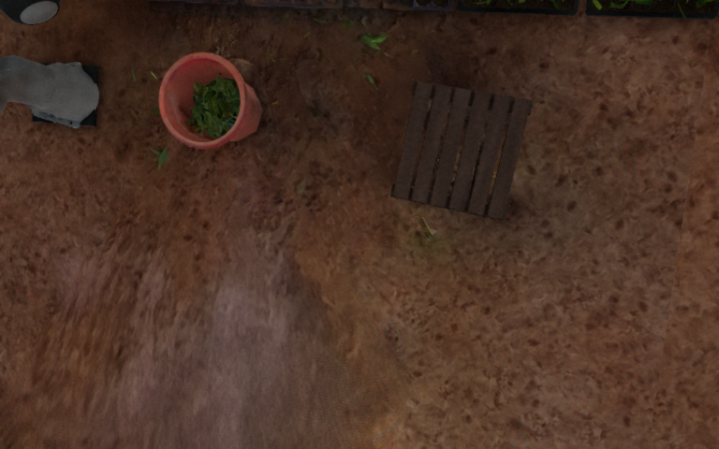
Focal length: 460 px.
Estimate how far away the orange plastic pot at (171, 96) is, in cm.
107.3
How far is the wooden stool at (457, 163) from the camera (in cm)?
96.5
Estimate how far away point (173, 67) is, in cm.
109.0
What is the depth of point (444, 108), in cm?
98.0
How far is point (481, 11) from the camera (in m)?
1.106
